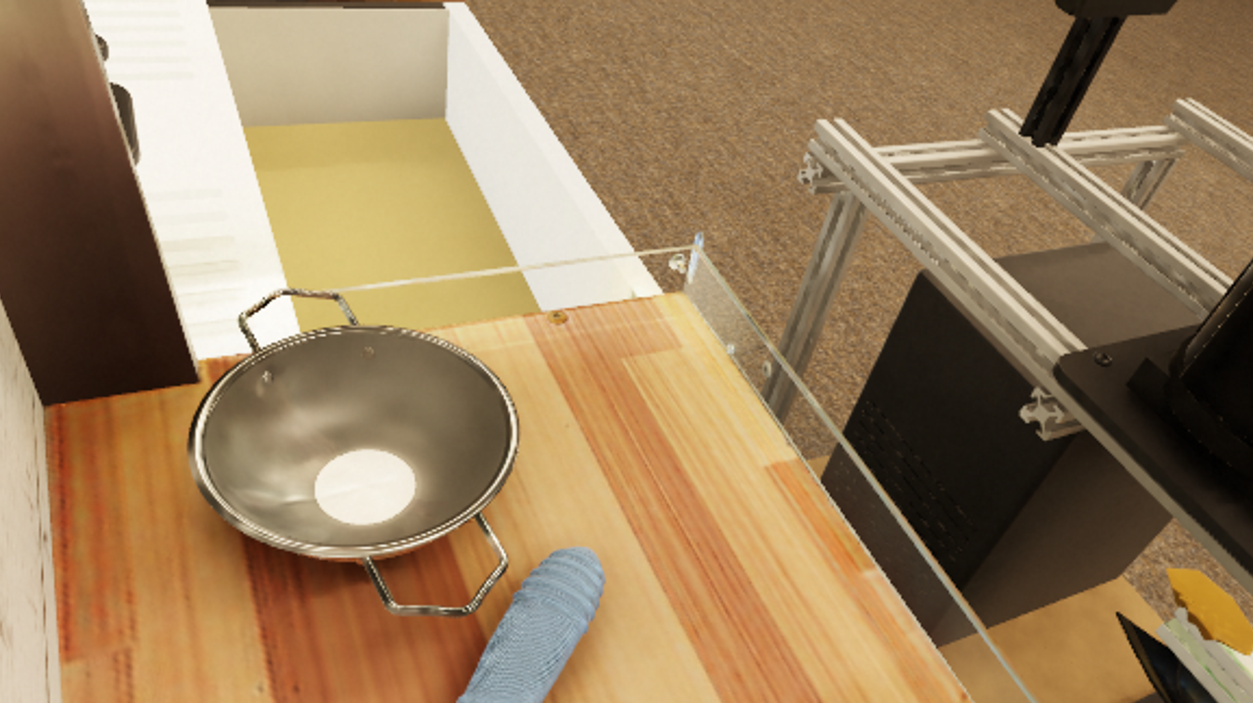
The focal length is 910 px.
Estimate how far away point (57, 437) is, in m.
0.29
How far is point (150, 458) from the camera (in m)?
0.29
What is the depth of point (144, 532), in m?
0.27
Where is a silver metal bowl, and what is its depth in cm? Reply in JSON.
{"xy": [315, 448], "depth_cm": 30.5}
